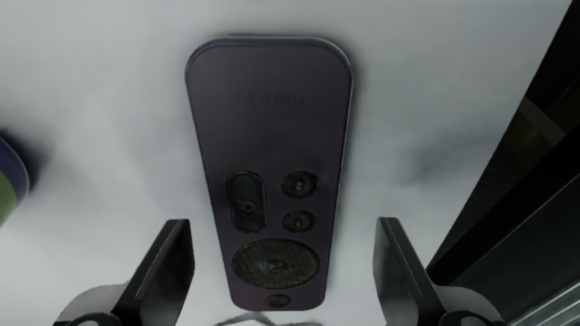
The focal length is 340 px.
Q: Determine whether the spot at pixel (x=370, y=315) is positioned to the right of the gripper in the frame.
(A) Yes (B) No
A: A
Q: How much should the hand move up or down, in its own frame, to line up with the spot at pixel (x=370, y=315)?
(A) up by 4 inches (B) down by 4 inches
A: B
Q: After a 1 inch push forward along its pointing axis, is the end effector still shy of the spot at pixel (x=370, y=315)?
(A) Yes (B) No
A: A
Q: Looking at this frame, how far are the fingertips from the spot at pixel (x=511, y=63)?
(A) 3 inches (B) 6 inches
A: A
Q: Is the gripper lined up with the spot at pixel (x=384, y=174) to within 0.8 inches?
(A) Yes (B) No
A: B
